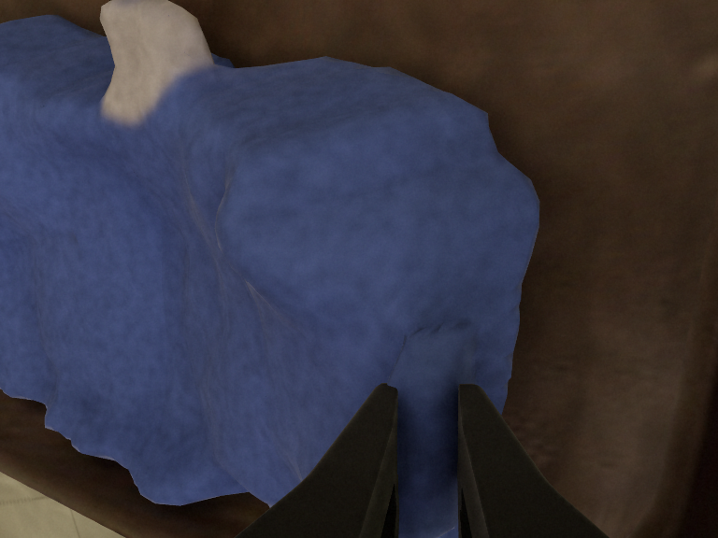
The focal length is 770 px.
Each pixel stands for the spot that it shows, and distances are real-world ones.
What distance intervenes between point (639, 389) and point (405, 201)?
0.215ft

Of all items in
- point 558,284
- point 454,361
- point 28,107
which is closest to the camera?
point 454,361

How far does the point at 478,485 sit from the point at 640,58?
0.312 feet

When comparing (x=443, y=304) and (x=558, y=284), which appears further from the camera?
(x=558, y=284)

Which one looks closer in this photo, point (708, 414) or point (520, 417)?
point (708, 414)

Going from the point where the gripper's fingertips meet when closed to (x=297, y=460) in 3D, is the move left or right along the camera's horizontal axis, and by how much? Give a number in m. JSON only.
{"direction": "left", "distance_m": 0.023}

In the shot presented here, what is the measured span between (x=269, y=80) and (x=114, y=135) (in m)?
0.043

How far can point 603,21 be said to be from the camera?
0.470 feet

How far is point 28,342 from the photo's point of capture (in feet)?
0.755

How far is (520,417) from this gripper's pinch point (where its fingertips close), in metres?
0.055

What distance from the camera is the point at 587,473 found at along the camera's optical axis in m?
0.160

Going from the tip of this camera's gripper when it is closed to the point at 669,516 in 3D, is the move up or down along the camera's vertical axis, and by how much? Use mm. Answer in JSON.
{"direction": "down", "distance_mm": 27}

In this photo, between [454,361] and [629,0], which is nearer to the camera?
[454,361]

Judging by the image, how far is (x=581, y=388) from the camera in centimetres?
15.8

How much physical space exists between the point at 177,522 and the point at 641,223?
0.139 meters

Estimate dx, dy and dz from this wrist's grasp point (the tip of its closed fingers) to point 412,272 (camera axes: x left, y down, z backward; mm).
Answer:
(2, -22, -1)

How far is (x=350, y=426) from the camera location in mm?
96

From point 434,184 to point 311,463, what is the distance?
5.8 cm

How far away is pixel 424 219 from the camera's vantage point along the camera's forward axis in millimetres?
121

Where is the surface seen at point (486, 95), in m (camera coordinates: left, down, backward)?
(-0.026, -0.035, -0.158)

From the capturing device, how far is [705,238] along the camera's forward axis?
14.0cm

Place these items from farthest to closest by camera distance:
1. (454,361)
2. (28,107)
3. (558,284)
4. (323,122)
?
(28,107)
(558,284)
(323,122)
(454,361)

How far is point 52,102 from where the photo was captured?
0.181 metres

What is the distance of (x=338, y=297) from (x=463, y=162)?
0.101 ft

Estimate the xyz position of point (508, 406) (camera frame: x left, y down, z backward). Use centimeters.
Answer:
(-3.2, 3.0, -16.7)

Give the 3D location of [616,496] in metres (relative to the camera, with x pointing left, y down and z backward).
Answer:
(-0.053, 0.047, -0.158)

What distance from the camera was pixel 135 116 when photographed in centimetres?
17.0
